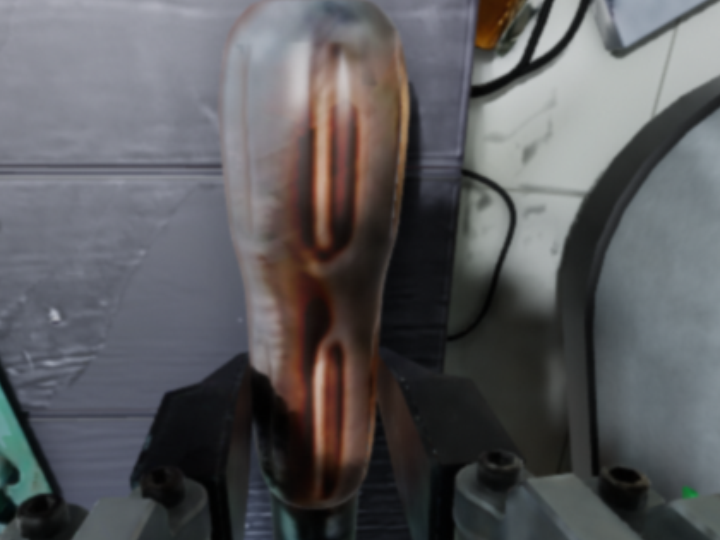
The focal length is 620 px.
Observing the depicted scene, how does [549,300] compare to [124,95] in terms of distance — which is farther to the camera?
[549,300]

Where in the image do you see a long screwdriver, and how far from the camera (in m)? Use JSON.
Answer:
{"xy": [302, 244], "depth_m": 0.104}

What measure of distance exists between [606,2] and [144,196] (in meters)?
0.443

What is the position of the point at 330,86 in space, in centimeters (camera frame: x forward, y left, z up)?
(9.8, 0.5, 2.7)

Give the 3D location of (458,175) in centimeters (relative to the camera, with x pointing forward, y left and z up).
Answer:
(14.8, -2.2, 2.0)

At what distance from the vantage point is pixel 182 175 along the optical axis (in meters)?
0.140

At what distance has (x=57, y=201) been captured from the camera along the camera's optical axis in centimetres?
13.8

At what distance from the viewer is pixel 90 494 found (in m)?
0.156

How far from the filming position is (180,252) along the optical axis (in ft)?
0.471

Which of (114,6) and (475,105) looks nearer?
(114,6)

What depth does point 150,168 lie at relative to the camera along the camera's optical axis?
0.460 ft

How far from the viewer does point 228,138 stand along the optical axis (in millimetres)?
105

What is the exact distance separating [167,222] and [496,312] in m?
0.456

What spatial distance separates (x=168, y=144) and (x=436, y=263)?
6.7 cm

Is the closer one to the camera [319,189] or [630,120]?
[319,189]

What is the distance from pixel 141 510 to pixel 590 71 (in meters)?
0.536

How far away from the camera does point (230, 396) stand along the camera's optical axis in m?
0.099

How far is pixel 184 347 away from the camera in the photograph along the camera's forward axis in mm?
149
